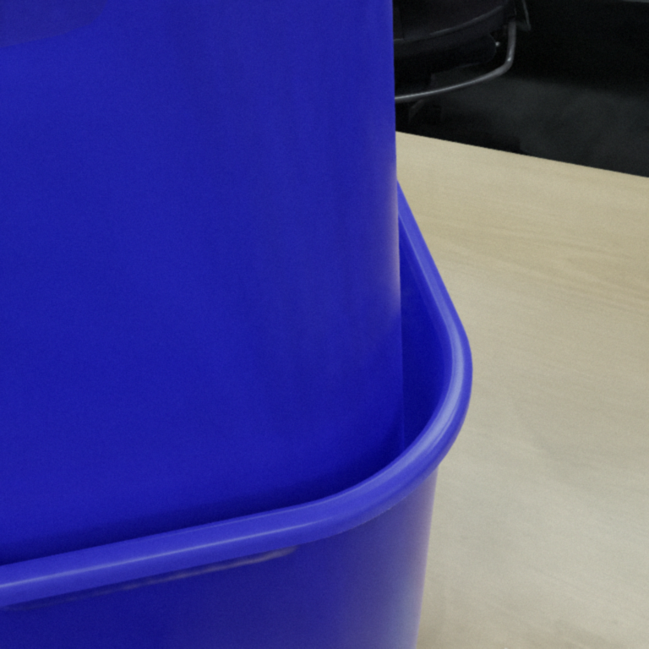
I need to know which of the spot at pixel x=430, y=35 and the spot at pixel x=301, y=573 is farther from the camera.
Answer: The spot at pixel x=430, y=35
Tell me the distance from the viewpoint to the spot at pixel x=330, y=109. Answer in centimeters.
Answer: 13.8 cm
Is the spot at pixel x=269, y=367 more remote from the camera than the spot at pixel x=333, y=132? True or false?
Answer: True
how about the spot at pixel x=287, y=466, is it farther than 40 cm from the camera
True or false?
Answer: False
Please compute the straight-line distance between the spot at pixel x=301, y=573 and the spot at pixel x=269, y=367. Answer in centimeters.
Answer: 7.3 cm
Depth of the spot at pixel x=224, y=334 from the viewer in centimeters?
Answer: 15.7 cm
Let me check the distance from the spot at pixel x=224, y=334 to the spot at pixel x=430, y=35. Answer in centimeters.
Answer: 170.4 cm
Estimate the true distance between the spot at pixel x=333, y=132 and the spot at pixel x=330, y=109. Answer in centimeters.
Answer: 0.5 cm
